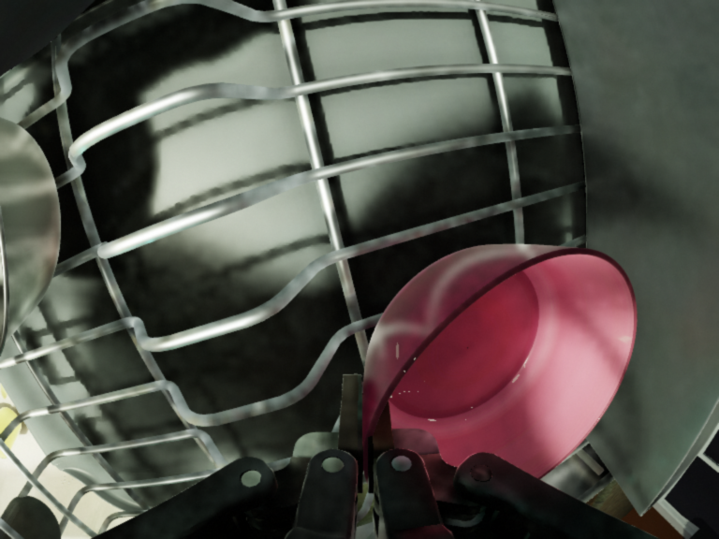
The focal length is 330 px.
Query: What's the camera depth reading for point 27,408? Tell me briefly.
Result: Approximately 5 inches.
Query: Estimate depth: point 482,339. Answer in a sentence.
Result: It's roughly 6 inches from the lens.
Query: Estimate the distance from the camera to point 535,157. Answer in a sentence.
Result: Point 535,157 sits about 6 inches away.
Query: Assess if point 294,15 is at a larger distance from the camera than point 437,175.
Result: no
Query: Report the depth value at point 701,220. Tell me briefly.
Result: 3 inches, roughly.
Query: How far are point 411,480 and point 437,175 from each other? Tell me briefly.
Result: Approximately 5 inches.
